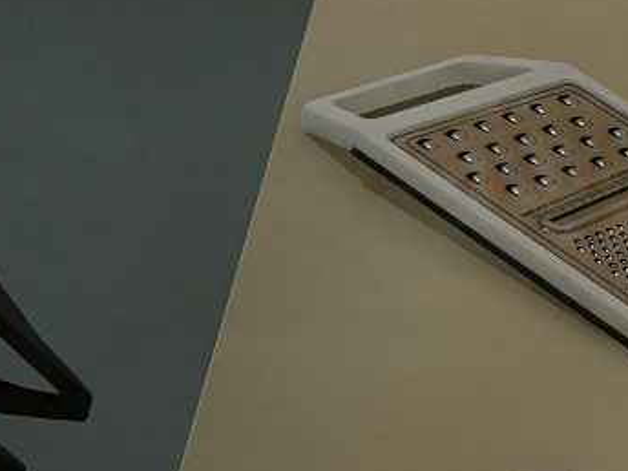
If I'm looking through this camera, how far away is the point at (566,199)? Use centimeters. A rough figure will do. 166cm
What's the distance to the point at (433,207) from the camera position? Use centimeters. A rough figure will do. 167cm
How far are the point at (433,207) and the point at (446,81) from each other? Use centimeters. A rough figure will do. 13cm
